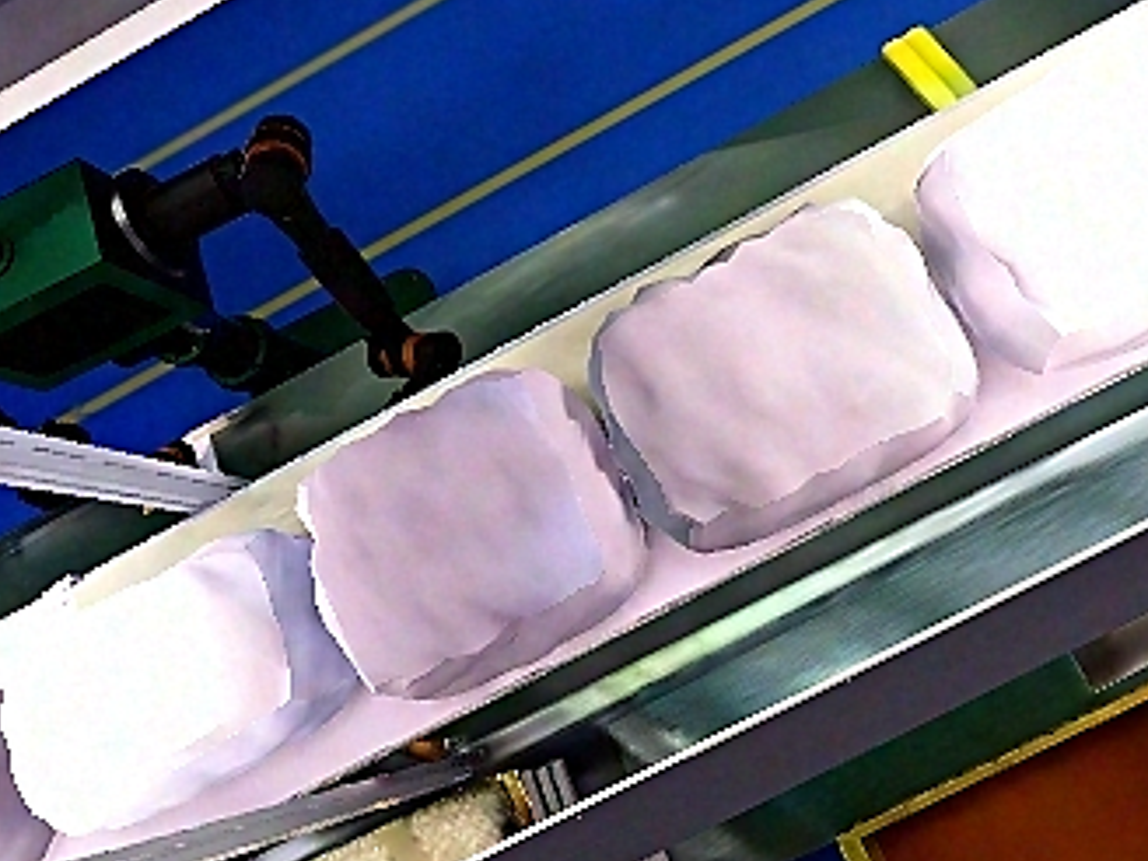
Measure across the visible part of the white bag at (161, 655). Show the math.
Actual size ≈ 25.1 cm
Edges: (126, 589), (226, 779)
Size in the image = √((226 - 126)² + (779 - 589)²) = 215 px
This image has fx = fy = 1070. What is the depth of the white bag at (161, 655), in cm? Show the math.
Distance = focal length × actual size / size in the image = 1070 × 25.1 / 215 = 124.9 cm
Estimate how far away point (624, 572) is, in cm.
117.5
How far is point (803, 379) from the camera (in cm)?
116.0
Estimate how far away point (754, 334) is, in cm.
118.5
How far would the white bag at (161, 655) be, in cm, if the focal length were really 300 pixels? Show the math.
Distance = focal length × actual size / size in the image = 300 × 25.1 / 215 = 35.0 cm
